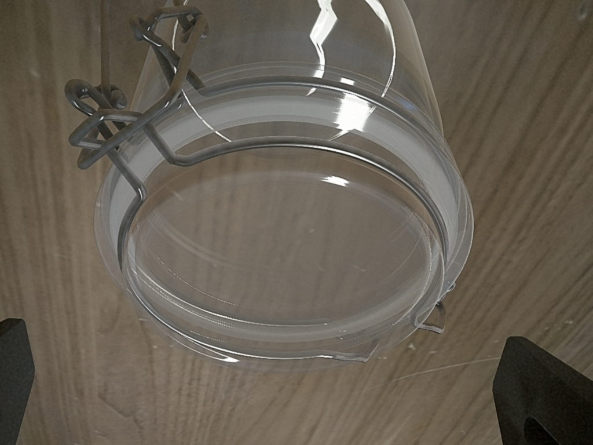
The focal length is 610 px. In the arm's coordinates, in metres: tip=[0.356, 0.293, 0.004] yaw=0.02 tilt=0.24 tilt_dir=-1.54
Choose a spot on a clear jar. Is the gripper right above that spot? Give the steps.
Clear jar: pixel (341, 211)
Spot straight below the gripper: (271, 289)
Offset right in the image ≈ 0.011 m
Offset up in the image ≈ 0.023 m
Image right, in the arm's axes = (cos(yaw), sin(yaw)) = (cos(0.02), sin(0.02)) = (1.000, 0.020)
Image up, in the arm's axes = (-sin(yaw), cos(yaw)) = (-0.020, 1.000)
Move = offset right × image right + offset up × image up = 0.011 × (1.000, 0.020) + 0.023 × (-0.020, 1.000) = (0.011, 0.023) m
New position = tip + move = (0.356, 0.293) + (0.011, 0.023) = (0.367, 0.316) m
Length of the move = √(0.011² + 0.023²) = 0.025 m
Lined up (within 0.02 m)? 0.025 ≥ 0.02, so no
